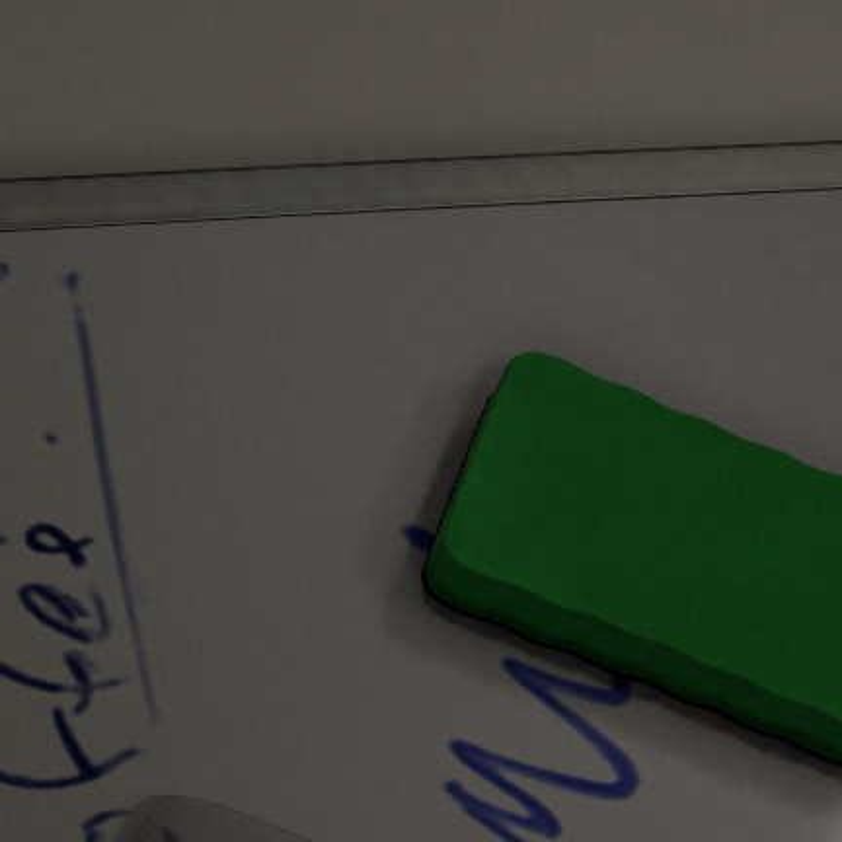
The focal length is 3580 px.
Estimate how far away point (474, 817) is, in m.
0.724
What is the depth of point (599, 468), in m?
0.744
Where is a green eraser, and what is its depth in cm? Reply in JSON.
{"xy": [788, 554], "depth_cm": 74.8}
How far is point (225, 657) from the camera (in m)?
0.725
